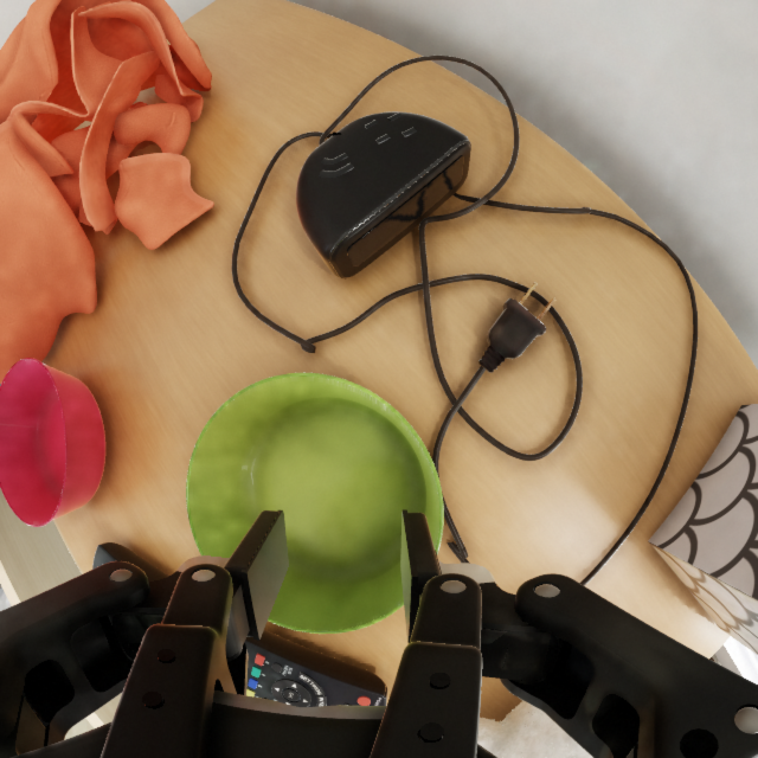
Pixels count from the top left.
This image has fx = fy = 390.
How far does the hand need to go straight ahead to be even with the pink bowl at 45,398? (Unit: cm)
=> about 12.4 cm
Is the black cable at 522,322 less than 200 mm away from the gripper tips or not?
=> yes
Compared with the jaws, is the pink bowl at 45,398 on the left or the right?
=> left
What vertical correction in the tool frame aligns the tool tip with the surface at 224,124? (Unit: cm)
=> up: 23.9 cm
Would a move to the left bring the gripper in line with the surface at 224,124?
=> yes
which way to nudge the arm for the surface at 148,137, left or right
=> left
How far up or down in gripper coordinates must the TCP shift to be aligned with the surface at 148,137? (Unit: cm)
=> up: 23.8 cm
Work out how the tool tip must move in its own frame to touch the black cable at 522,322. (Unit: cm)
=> right: 8.2 cm, up: 7.2 cm, forward: 7.2 cm
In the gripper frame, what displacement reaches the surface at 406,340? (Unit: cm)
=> right: 2.6 cm, up: 6.3 cm, forward: 9.5 cm
